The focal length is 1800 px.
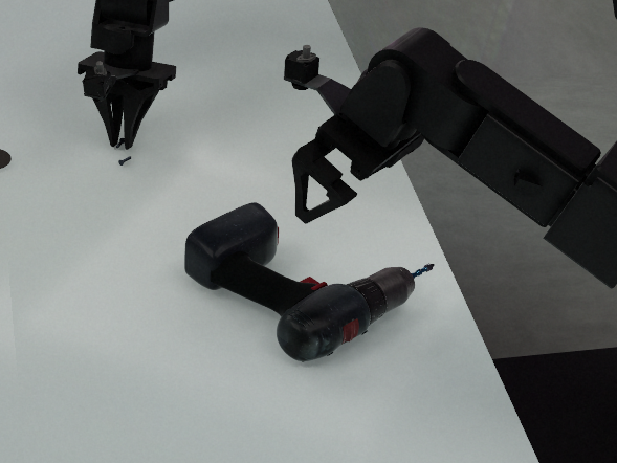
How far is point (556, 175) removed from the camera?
5.197 ft

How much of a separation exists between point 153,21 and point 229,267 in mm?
353

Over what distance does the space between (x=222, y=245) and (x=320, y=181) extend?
233 millimetres

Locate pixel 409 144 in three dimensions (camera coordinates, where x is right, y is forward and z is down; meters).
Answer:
(0.096, 1.715, -0.083)

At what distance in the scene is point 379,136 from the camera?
165.0 cm

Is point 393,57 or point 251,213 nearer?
point 393,57

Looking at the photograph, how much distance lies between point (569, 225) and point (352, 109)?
0.228 meters

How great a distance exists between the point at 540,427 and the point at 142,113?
76.2 cm

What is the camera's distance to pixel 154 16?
2.052 meters

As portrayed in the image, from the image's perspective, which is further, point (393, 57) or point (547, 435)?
point (547, 435)

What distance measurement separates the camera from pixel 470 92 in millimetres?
1595

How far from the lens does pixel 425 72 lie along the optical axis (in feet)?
5.259

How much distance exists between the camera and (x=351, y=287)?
182.2 cm

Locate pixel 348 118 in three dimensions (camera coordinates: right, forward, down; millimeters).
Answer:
(37, 1684, -105)

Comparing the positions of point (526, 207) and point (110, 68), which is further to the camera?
point (110, 68)

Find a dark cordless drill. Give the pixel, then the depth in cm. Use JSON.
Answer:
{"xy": [336, 309], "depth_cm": 179.3}

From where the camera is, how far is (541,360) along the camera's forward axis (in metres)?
2.644

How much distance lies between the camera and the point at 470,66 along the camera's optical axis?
1.613 metres
